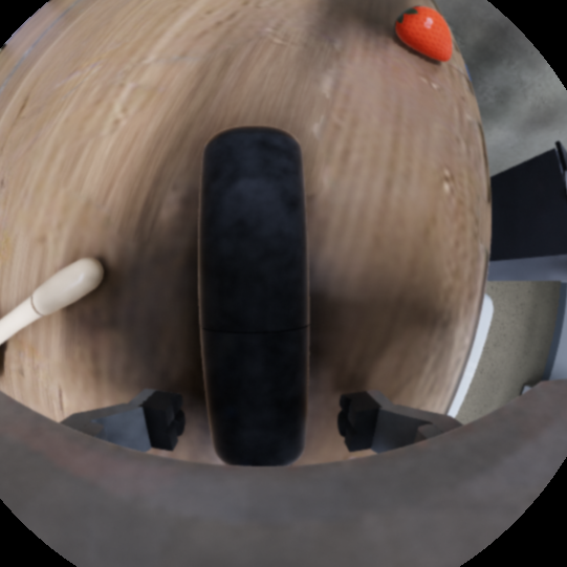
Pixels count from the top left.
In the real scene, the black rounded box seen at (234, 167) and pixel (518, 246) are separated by 361mm, point to point.
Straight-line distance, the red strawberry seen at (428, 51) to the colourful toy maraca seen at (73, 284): 252mm.
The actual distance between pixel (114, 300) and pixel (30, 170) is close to 117mm.
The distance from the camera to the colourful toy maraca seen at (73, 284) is 72mm.
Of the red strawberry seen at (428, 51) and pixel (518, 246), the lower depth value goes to the red strawberry seen at (428, 51).
